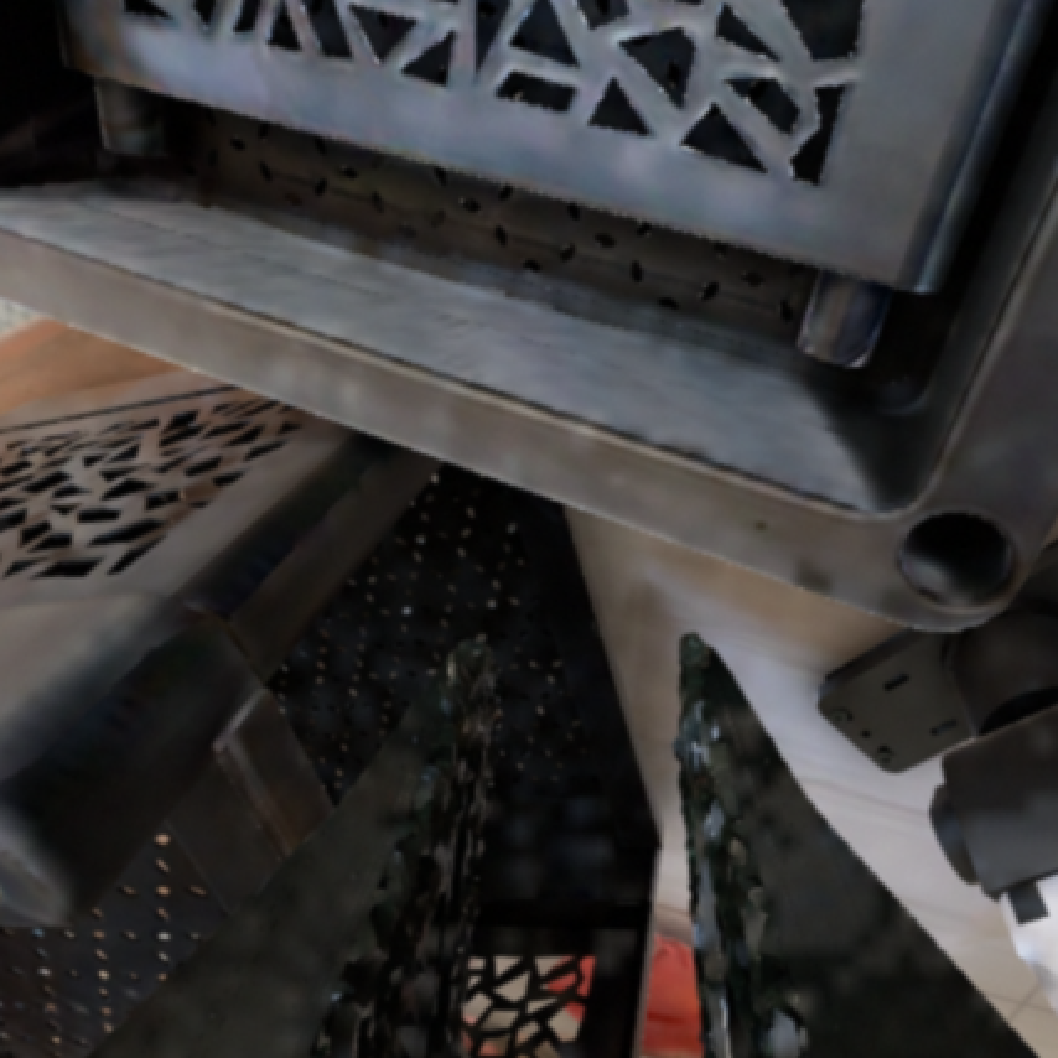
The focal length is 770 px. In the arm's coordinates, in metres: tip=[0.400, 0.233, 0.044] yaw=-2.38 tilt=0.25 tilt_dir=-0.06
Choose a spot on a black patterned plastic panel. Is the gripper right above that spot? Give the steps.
Black patterned plastic panel: at (932, 55)
Spot straight below the gripper: (675, 358)
Gap right in the image ≈ 0.054 m
Gap up in the image ≈ 0.078 m
Image right, in the arm's axes = (cos(yaw), sin(yaw)) = (cos(-2.38), sin(-2.38)) = (-0.724, -0.690)
Image up, in the arm's axes = (-sin(yaw), cos(yaw)) = (0.690, -0.724)
Move = gap right × image right + gap up × image up = 0.054 × (-0.724, -0.690) + 0.078 × (0.690, -0.724) = (0.015, -0.094) m
Target = tip + move = (0.400, 0.233) + (0.015, -0.094) = (0.415, 0.139) m
Distance to move = √(0.015² + (-0.094)²) = 0.095 m
Lined up (within 0.02 m)? 0.095 ≥ 0.02, so no
